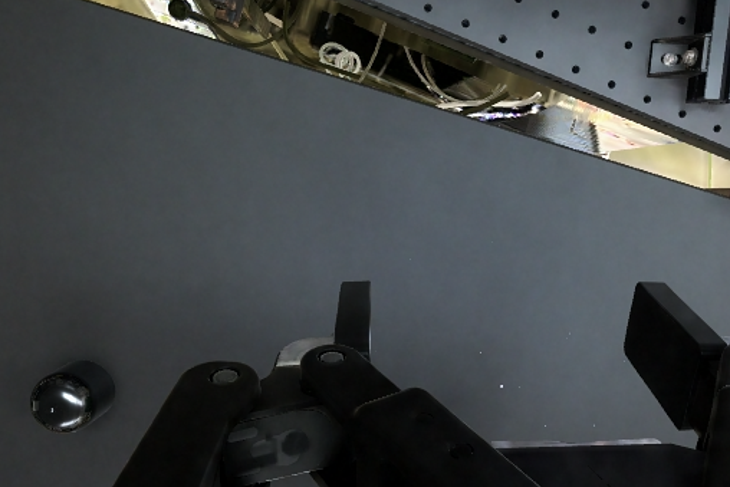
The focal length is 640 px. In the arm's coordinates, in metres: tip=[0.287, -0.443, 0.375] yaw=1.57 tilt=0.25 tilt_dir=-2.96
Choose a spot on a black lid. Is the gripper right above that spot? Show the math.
Black lid: at (84, 385)
Going straight down, the gripper lands at: (433, 220)
Error right in the image ~ -0.282 m
Error up in the image ~ -0.131 m
Image right, in the arm's axes = (cos(yaw), sin(yaw)) = (cos(1.57), sin(1.57)) = (0.001, 1.000)
Image up, in the arm's axes = (-sin(yaw), cos(yaw)) = (-1.000, 0.001)
Move = error right * image right + error up * image up = -0.282 * (0.001, 1.000) + (-0.131) * (-1.000, 0.001) = (0.131, -0.282) m
Goal = tip + move = (0.287, -0.443) + (0.131, -0.282) = (0.418, -0.725) m
Distance to move = sqrt(0.131**2 + (-0.282)**2) = 0.311 m
Lined up (within 0.02 m)? 0.311 >= 0.02, so no
